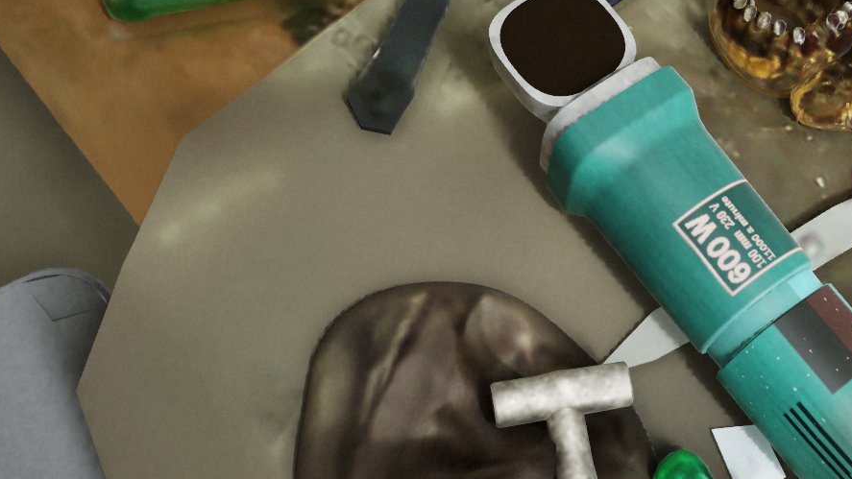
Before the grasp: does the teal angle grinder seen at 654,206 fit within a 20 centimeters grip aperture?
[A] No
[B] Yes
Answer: B
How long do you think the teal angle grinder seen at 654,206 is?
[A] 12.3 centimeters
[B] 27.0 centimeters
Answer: A
